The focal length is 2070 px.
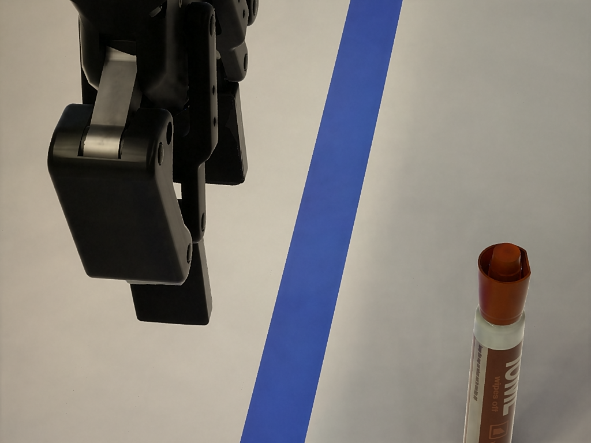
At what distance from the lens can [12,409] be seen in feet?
2.599

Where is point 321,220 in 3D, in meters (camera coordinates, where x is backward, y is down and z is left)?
(-0.863, -0.001, -0.011)

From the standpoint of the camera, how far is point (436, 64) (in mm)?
932

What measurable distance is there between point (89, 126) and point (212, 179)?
13.1 cm

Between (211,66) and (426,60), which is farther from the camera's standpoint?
(426,60)

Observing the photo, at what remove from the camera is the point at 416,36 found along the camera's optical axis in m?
0.945

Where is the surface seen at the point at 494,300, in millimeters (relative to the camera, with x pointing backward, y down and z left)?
(-688, 26, -66)

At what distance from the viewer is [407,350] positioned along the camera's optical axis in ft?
2.666

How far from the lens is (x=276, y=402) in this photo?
794mm

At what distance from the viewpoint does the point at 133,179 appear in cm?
50.7

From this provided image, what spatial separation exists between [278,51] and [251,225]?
0.111 meters

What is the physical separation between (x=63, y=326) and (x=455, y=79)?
0.221 metres

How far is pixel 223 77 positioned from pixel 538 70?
344mm

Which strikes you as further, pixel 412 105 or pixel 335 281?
pixel 412 105

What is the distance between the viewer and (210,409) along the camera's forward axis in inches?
31.19

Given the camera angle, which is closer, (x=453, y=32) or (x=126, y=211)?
(x=126, y=211)

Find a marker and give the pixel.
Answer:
[497,364]

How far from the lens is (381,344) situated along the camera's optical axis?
32.09 inches
